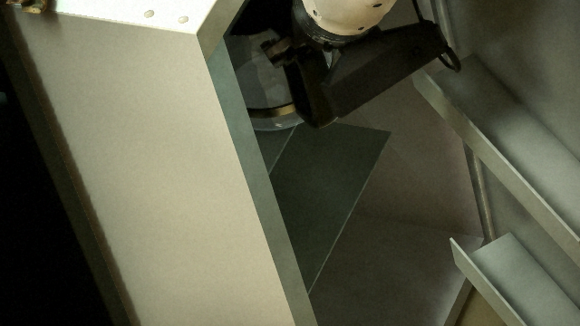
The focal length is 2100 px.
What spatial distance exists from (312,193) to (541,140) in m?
0.38

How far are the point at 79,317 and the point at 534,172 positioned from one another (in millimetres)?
544

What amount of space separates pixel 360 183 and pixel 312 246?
0.11 m

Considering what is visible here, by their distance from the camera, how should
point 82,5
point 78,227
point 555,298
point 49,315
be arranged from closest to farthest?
point 82,5
point 78,227
point 49,315
point 555,298

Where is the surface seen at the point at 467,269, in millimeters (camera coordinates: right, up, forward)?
(223, -134, 2634)

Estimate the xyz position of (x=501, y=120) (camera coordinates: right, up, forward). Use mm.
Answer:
(240, 48, 2378)

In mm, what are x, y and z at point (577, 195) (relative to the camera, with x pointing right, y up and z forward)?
(313, -35, 2277)

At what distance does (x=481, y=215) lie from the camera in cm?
274.0

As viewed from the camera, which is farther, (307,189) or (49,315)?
(307,189)

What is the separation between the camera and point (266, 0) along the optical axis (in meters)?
2.31

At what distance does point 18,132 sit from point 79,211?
113 millimetres

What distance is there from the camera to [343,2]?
1.95m

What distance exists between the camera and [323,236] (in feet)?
8.42

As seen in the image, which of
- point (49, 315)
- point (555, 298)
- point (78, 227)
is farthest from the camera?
point (555, 298)

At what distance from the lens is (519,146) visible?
7.694 ft

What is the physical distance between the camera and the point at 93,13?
78.88 inches

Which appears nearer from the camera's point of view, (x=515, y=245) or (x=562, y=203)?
(x=562, y=203)

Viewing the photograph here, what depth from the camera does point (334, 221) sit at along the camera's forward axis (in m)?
2.58

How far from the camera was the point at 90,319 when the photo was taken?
2.39 metres

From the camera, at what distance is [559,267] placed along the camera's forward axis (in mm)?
2573

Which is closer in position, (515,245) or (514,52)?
(514,52)

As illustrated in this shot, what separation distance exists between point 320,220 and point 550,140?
365 millimetres

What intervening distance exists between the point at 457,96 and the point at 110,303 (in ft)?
1.54
